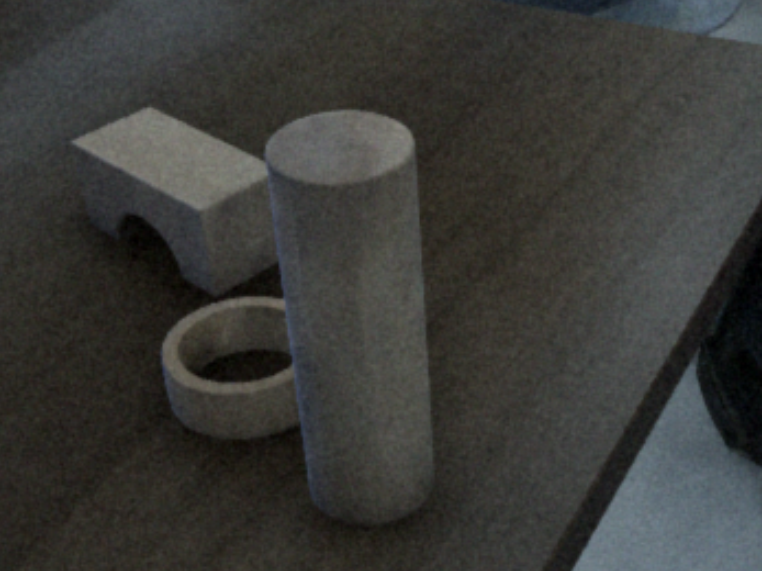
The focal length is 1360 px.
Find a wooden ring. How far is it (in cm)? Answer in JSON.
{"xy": [200, 407], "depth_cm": 32.8}
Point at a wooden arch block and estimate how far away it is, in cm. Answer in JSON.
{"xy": [148, 176], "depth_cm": 37.9}
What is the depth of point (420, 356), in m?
0.290
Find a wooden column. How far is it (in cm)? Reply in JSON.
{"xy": [350, 168], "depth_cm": 25.7}
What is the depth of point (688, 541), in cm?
128.3
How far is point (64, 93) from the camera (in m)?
0.488
